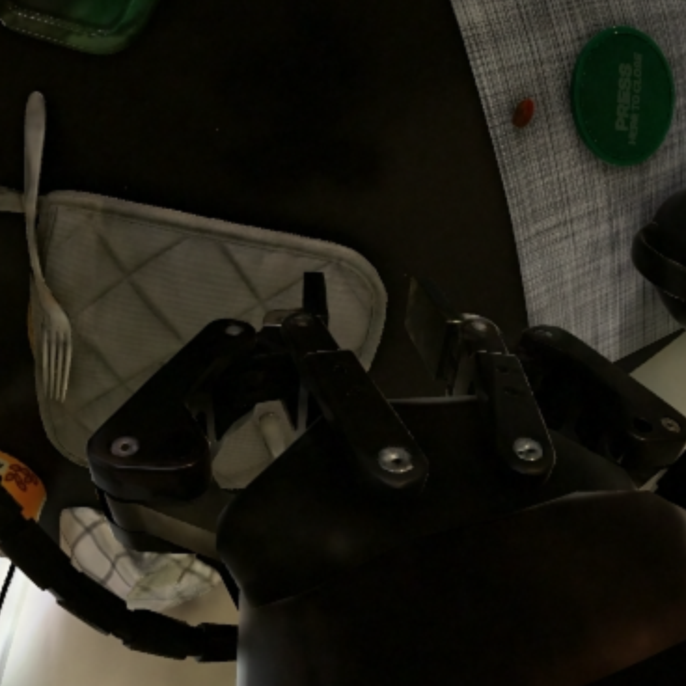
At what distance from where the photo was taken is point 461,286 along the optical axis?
11.06 inches

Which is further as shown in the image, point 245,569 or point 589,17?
point 589,17

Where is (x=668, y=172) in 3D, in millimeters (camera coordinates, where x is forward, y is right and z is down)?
(252, 229, -111)

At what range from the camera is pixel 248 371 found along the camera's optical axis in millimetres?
120

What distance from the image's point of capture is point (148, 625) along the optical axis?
0.261 ft

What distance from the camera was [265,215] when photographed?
0.240m

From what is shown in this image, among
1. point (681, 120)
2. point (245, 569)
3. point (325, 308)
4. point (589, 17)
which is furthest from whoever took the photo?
point (681, 120)

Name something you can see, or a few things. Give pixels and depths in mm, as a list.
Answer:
- silver fork [32, 138]: 185 mm
- green lid [640, 88]: 212 mm

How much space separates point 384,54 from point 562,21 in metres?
0.108

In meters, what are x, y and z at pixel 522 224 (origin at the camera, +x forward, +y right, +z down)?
(0.261, 0.110, -0.070)

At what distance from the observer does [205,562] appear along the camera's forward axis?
16.55 inches

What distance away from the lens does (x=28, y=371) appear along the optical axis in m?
0.274

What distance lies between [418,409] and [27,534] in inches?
3.31

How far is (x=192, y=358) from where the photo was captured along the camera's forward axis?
10.3 cm

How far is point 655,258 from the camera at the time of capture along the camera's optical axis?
21.6 centimetres

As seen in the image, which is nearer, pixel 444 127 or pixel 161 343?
pixel 444 127

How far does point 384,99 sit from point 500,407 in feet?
0.606

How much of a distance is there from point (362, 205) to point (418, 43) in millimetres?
94
